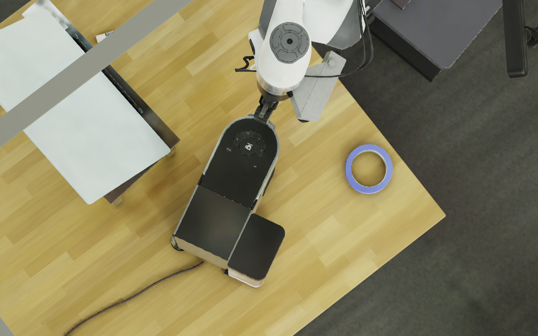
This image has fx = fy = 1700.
Not the length, the width: how wide is the blue tape roll, in metres? Answer in JSON. Answer: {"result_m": 0.10}
Estimate the camera's range to the black coffee machine. In metres, please. Answer in JSON. Answer: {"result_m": 3.28}
